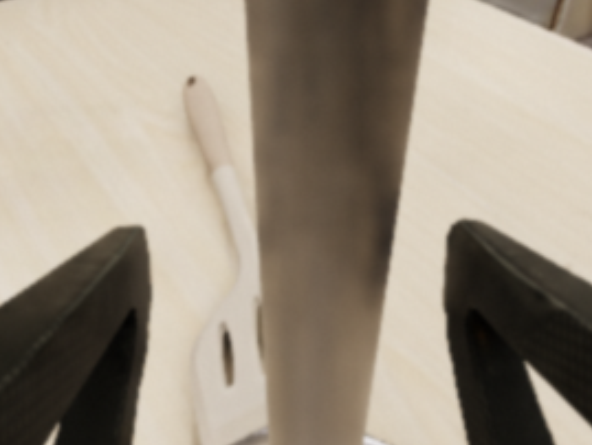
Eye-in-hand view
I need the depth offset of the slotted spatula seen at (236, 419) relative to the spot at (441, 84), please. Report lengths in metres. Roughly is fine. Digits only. -0.25
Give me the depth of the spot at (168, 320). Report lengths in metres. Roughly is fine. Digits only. 0.31
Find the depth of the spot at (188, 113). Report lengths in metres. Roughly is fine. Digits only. 0.43
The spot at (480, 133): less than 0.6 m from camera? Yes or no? yes
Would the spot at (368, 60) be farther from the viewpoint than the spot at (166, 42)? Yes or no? no
